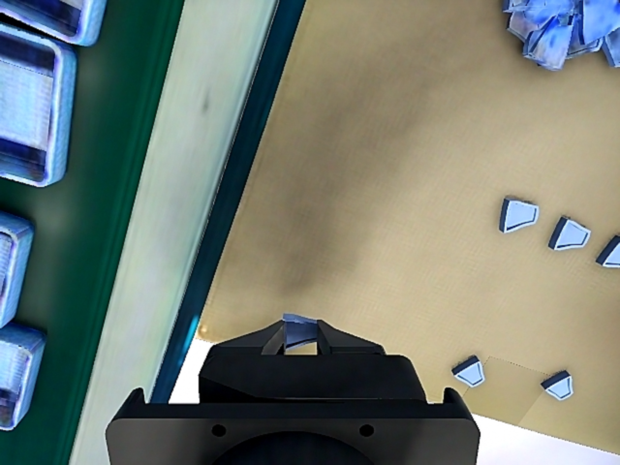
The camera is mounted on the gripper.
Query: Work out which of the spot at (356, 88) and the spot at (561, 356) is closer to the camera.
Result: It's the spot at (356, 88).
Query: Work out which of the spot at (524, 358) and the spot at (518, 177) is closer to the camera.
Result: It's the spot at (518, 177).
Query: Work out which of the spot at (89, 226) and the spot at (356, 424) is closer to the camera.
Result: It's the spot at (356, 424).
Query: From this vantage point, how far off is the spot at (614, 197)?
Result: Looks like 9.0 in.
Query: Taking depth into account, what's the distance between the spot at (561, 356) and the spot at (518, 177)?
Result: ~5.6 in
